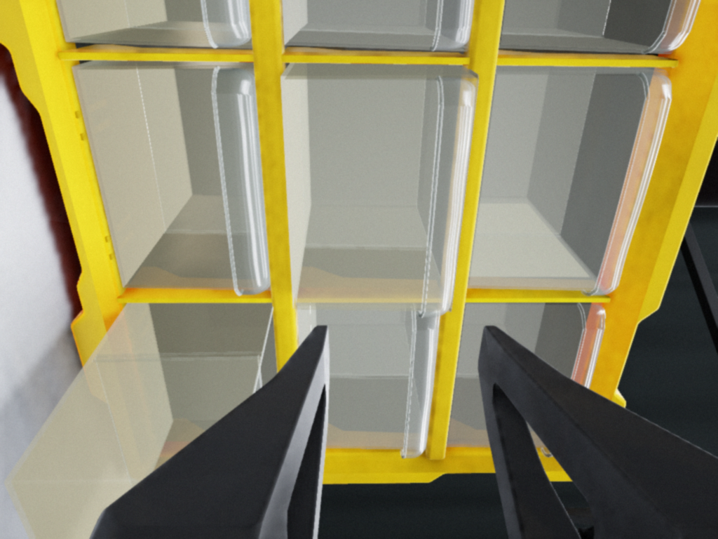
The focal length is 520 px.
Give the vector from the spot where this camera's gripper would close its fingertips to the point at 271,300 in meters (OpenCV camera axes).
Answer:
(-0.059, -0.003, 0.146)

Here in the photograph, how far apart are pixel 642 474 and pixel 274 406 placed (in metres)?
0.05

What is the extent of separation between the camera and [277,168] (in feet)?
0.80

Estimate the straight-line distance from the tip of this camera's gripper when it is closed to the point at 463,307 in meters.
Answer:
0.16

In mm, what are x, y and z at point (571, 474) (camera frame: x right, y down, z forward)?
(33, 32, 82)

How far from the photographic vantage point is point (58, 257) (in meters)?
0.27

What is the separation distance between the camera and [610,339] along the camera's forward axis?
0.972 feet

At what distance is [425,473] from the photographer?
0.34 meters

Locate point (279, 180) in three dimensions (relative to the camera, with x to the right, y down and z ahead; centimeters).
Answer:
(-3.8, -4.2, 24.7)

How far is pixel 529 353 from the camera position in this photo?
0.11m

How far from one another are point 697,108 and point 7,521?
35.3 cm

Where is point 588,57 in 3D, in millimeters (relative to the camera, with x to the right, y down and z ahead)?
(102, -94, 231)

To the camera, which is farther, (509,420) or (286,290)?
(286,290)

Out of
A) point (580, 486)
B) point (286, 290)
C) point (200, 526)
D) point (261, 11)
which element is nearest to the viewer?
point (200, 526)

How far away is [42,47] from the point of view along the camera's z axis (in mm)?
215

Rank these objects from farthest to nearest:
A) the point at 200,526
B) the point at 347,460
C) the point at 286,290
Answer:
the point at 347,460 → the point at 286,290 → the point at 200,526

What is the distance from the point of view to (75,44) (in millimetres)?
231

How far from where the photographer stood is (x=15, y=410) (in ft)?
0.76

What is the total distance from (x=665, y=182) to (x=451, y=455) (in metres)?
0.21

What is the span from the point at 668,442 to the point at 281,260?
8.37 inches

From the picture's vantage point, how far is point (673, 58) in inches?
9.04

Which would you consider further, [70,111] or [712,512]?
[70,111]

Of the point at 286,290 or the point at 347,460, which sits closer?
the point at 286,290

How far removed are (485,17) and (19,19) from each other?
18.8 cm

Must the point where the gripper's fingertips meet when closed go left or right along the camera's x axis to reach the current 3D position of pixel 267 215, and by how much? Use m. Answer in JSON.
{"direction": "left", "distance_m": 0.057}

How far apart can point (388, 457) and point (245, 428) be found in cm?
28.4

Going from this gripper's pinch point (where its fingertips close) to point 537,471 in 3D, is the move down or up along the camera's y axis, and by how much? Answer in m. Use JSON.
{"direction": "down", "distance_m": 0.024}
